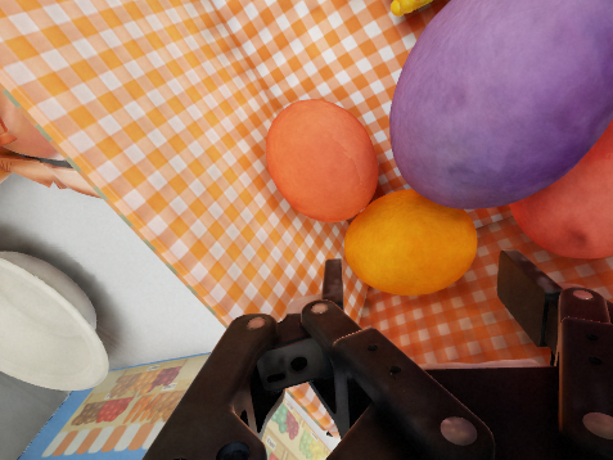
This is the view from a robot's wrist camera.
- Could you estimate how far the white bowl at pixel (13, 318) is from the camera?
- about 34.2 cm
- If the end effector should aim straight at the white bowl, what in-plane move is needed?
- left: 31.7 cm / down: 11.4 cm
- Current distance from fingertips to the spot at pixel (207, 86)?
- about 11.4 cm
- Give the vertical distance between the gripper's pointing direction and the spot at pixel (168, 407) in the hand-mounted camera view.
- down: 15.3 cm
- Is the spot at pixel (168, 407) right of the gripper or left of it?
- left
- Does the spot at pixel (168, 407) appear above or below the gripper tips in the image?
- below
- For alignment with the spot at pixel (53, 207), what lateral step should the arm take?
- left: 22.9 cm
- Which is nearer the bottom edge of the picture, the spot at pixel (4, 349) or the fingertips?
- the spot at pixel (4, 349)
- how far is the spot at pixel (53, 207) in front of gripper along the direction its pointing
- about 10.6 cm
